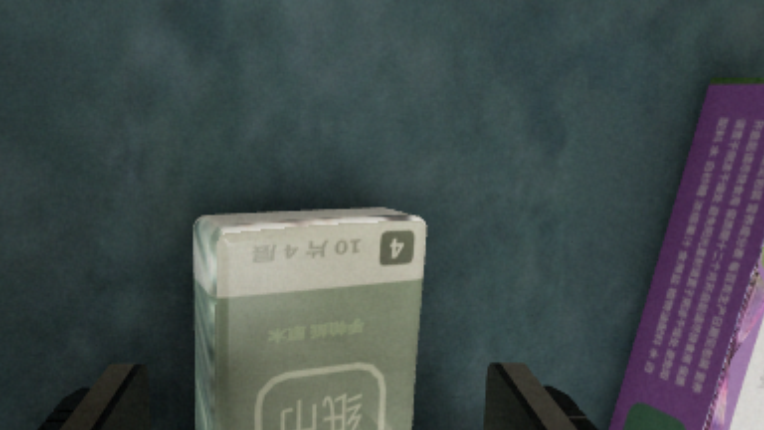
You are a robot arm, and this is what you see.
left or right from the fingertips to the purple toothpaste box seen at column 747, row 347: Right.
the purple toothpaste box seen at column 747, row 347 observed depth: 0.208 metres.
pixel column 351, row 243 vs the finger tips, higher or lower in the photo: Higher.
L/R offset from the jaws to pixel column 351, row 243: 0.008 metres to the right.
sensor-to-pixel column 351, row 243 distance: 0.162 metres.
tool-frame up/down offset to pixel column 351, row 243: 0.031 metres up.
